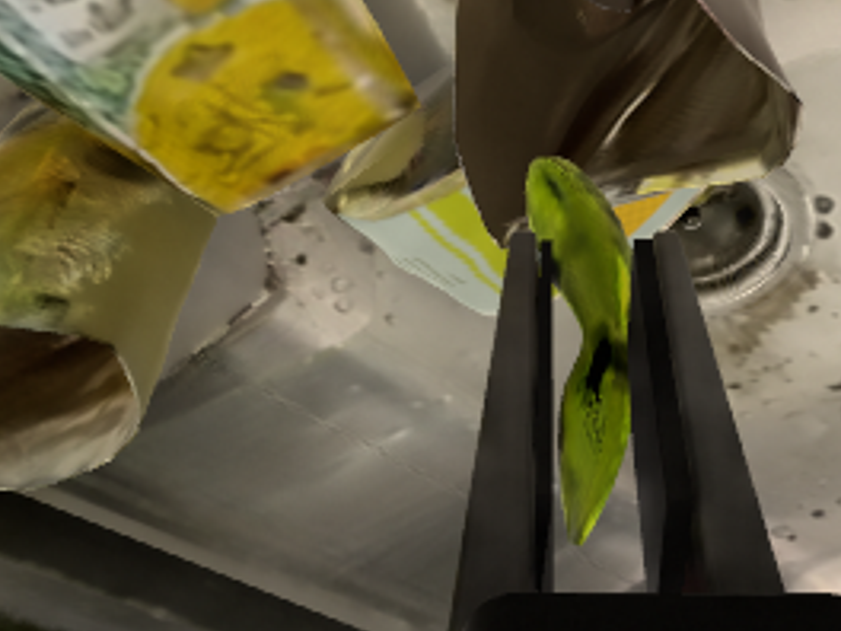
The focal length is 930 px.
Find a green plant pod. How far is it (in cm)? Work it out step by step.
Pixel: (600, 294)
Edges: (569, 159), (610, 493)
Size in the image = √((610 − 569)² + (493 − 159)²) = 337 px
True size ≈ 5.8 cm
Depth = focal length × true size ÷ size in the image = 930 × 5.8 ÷ 337 = 16.0 cm
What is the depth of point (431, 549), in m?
0.393
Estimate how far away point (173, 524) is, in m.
0.324
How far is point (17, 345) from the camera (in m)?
0.291
